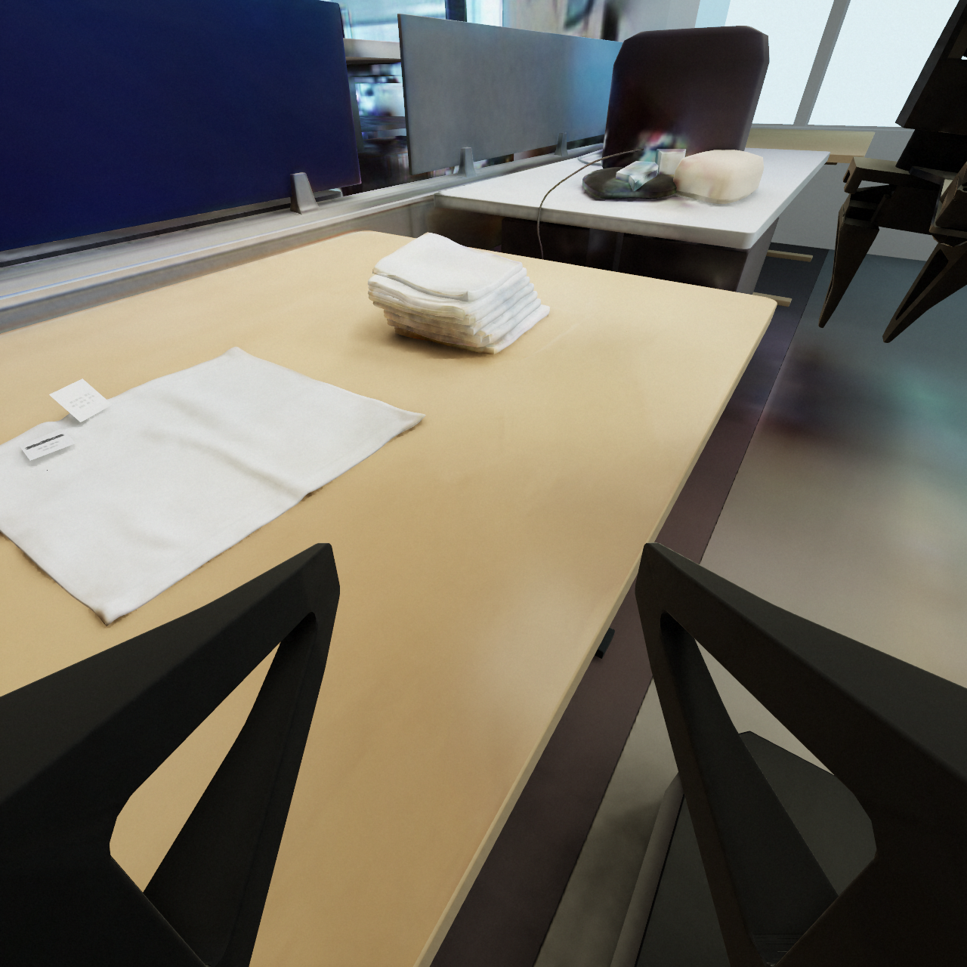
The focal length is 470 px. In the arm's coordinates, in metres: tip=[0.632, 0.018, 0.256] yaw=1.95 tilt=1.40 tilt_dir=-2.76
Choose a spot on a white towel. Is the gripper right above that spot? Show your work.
White towel: at (120, 482)
Going straight down, the gripper lands at: (488, 818)
Gap right in the image: about -0.313 m
Gap up in the image: about 0.244 m
Image right, in the arm's axes = (cos(yaw), sin(yaw)) = (cos(1.95), sin(1.95)) = (-0.370, 0.929)
Image up, in the arm's axes = (-sin(yaw), cos(yaw)) = (-0.929, -0.370)
Move = gap right * image right + gap up * image up = -0.313 * (-0.370, 0.929) + 0.244 * (-0.929, -0.370) = (-0.111, -0.381) m
New position = tip + move = (0.632, 0.018) + (-0.111, -0.381) = (0.521, -0.363) m
Distance to move = sqrt((-0.111)^2 + (-0.381)^2) = 0.397 m
Lined up (within 0.02 m)? 0.397 >= 0.02, so no
